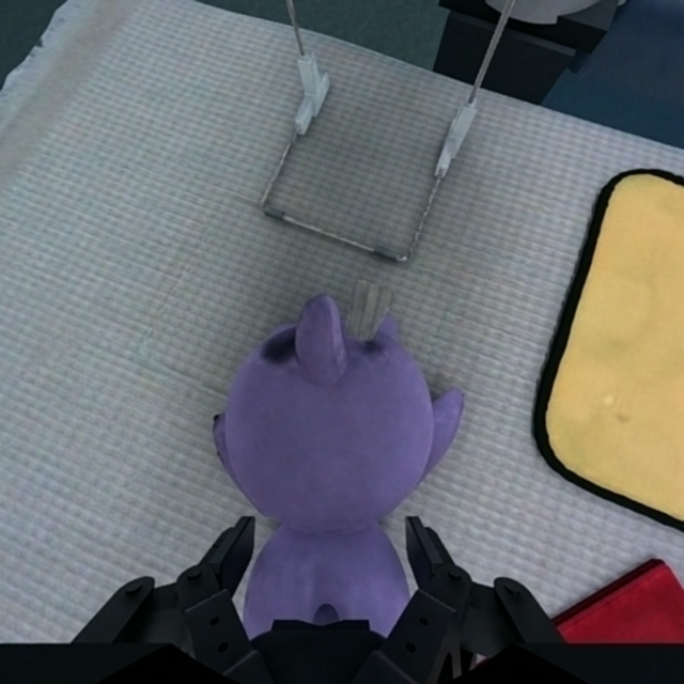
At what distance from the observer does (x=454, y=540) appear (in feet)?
0.578

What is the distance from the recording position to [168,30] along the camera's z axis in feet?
0.854

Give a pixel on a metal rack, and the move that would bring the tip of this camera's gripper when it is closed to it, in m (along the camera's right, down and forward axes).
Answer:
[306, 61], offset (-0.023, -0.341, 0.057)

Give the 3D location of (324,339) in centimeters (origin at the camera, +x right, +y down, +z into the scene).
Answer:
(-0.7, -0.1, 10.1)

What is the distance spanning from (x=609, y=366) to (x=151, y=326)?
37.8 cm

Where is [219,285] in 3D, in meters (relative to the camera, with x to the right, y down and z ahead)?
(-0.108, -0.049, 0.211)

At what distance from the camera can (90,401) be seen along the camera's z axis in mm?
196

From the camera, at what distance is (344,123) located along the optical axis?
23.8 centimetres

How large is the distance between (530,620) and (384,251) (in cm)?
21.2

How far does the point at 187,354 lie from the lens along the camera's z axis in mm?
201

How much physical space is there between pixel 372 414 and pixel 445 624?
0.065 m

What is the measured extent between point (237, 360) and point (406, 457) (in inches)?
5.95

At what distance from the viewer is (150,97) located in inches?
9.67

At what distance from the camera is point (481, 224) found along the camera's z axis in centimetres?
21.8

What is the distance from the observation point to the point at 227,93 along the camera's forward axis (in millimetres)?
245

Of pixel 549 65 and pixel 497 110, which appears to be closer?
pixel 497 110

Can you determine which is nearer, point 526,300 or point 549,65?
point 526,300

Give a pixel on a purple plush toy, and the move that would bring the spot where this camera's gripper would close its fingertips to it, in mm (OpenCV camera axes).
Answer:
(360,413), offset (15, -77, -33)

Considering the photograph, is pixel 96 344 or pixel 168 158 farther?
pixel 168 158
